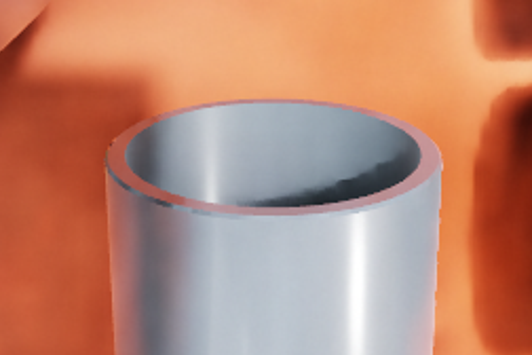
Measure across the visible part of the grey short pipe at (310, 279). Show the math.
Real span ≈ 2.8 cm
Endpoints: (111, 279), (436, 279)
Apparent span = 436 - 111 = 325 px
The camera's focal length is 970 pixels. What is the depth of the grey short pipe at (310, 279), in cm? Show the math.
Depth = focal length · real span / apparent span = 970 · 2.8 / 325 = 8.4 cm
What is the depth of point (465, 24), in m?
0.101
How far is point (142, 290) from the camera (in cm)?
8.2
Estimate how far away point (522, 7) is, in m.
0.100
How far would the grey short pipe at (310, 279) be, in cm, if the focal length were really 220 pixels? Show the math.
Depth = focal length · real span / apparent span = 220 · 2.8 / 325 = 1.9 cm
